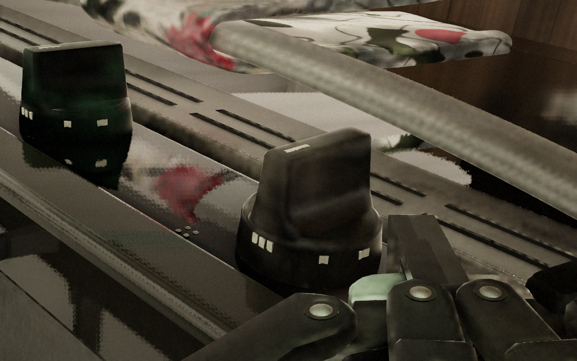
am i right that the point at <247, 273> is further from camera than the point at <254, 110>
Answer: No
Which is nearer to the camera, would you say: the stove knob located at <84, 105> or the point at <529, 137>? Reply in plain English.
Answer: the point at <529, 137>
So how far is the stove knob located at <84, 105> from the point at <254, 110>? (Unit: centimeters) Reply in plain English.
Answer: About 11 centimetres apart.
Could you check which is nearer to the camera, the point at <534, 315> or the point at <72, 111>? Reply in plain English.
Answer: It's the point at <534, 315>.
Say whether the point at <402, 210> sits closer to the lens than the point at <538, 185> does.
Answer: No
